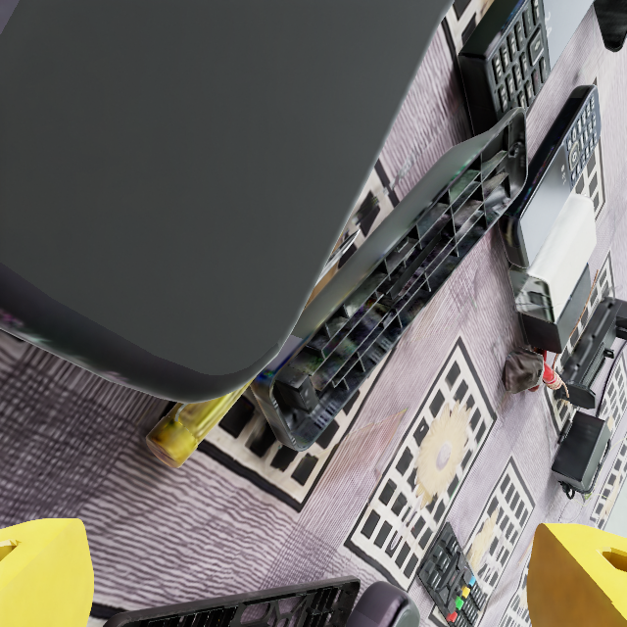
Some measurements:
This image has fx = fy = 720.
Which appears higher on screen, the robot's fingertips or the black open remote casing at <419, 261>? the black open remote casing at <419, 261>
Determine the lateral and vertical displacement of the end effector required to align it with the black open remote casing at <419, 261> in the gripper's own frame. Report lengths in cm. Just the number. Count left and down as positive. (-4.5, 5.6)
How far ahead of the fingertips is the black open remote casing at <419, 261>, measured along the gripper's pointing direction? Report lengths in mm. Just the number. 225
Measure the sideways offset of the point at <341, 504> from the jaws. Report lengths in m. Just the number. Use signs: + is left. -0.012
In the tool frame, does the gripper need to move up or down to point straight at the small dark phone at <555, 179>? down
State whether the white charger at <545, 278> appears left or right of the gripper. right
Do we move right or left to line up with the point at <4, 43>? left
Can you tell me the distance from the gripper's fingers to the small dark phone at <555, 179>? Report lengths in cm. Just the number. 38.1
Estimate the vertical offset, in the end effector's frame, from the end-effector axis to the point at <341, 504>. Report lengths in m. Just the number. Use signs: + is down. 0.183
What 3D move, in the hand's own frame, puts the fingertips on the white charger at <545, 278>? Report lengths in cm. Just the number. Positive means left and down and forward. (-13.6, 11.0, 32.5)
